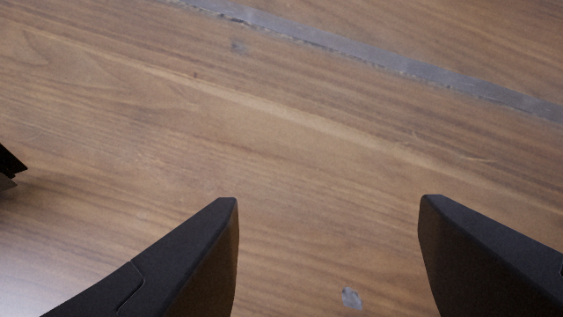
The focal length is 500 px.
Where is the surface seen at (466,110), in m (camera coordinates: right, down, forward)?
(0.162, -0.042, 0.436)

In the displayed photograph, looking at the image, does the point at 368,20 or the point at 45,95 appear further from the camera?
the point at 368,20

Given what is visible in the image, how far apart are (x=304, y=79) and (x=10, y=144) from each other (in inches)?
9.43

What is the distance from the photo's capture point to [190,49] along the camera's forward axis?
42.9 centimetres

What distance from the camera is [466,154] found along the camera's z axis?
0.420 metres

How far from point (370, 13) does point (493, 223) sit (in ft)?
1.331

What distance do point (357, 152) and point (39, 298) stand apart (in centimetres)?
26.0

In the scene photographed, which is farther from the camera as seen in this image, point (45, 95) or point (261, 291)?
point (45, 95)

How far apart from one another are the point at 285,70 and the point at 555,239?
26.0 cm

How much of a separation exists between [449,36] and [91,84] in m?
0.320

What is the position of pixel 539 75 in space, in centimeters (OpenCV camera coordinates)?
(23.7, -7.6, 45.8)

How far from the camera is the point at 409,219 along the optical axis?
39.4 cm

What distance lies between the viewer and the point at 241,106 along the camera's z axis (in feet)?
1.361

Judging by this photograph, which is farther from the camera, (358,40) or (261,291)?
(358,40)

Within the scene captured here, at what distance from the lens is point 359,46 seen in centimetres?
44.9

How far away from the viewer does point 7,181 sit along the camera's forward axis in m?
0.335

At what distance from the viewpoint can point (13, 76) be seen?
0.403m

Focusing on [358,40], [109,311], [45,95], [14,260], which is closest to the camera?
[109,311]

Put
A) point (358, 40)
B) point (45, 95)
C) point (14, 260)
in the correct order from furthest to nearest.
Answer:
point (358, 40) > point (45, 95) > point (14, 260)

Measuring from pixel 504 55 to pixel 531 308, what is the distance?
448mm

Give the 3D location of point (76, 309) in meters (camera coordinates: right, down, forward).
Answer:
(-0.025, 0.019, 0.061)

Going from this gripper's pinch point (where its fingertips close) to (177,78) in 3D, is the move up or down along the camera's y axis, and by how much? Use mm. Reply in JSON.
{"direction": "up", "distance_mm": 80}

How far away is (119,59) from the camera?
16.49 inches

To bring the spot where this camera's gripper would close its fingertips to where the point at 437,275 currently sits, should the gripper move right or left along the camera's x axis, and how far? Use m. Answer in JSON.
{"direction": "right", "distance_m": 0.020}

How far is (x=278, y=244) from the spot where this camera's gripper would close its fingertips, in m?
0.271

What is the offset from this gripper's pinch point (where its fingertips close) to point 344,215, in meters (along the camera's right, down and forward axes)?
(0.039, 0.031, 0.279)

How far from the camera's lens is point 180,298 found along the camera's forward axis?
0.222ft
